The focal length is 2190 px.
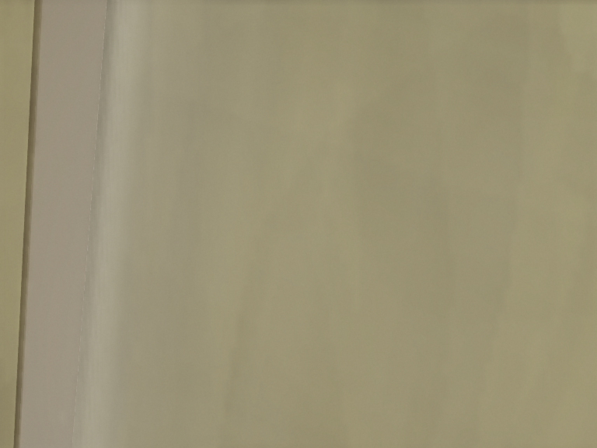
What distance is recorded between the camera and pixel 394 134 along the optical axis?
41.2 cm

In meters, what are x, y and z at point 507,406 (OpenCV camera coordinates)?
(0.043, 0.038, 0.451)

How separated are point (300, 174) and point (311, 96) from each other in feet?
0.067

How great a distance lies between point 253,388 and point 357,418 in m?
0.024

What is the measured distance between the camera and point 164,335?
1.546 feet

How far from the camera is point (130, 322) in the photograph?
18.58 inches

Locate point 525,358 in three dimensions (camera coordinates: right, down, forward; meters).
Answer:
(0.045, 0.027, 0.440)

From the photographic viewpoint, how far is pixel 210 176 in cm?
43.5

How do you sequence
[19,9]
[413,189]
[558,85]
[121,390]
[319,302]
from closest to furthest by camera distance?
[19,9]
[558,85]
[413,189]
[319,302]
[121,390]

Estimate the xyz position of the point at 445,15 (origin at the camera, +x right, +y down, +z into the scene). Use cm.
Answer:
(2.6, -3.7, 38.9)

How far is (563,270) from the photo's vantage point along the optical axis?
16.57 inches

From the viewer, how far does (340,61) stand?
1.325ft

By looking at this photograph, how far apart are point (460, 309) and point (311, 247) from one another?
0.106ft

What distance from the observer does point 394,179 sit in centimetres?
41.9

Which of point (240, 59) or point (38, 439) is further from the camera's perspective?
point (38, 439)

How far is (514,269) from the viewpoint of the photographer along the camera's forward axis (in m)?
0.425

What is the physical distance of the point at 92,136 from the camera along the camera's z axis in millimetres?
425

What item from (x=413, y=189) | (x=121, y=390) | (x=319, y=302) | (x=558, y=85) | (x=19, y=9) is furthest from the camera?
(x=121, y=390)

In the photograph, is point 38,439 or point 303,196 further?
point 38,439

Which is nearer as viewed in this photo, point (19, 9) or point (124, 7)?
point (19, 9)

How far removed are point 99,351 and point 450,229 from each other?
0.097 metres

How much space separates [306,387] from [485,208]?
2.83 inches
